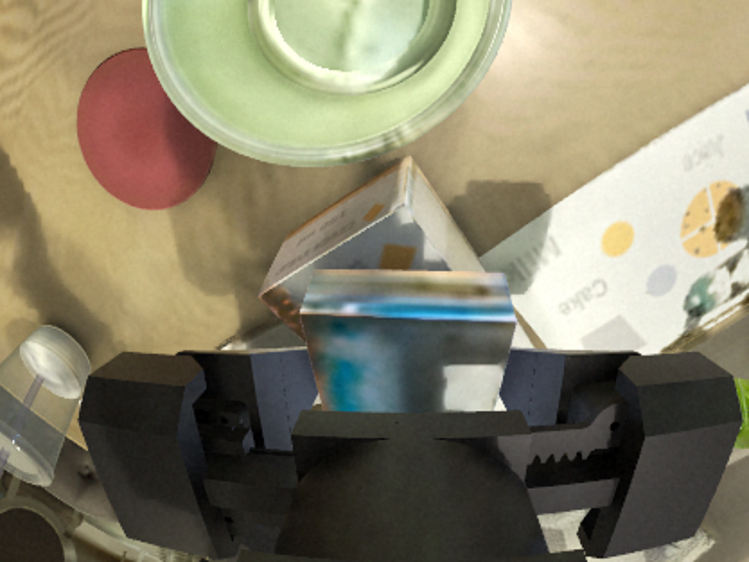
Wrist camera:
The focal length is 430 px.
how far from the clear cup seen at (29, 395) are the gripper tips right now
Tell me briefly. Around 0.269 m, I'd say.
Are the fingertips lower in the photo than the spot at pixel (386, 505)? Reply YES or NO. NO.
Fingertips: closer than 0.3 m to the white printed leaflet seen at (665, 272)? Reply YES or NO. YES
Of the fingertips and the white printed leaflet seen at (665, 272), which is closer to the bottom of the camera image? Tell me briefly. The fingertips are nearer the bottom of the camera image than the white printed leaflet seen at (665, 272).
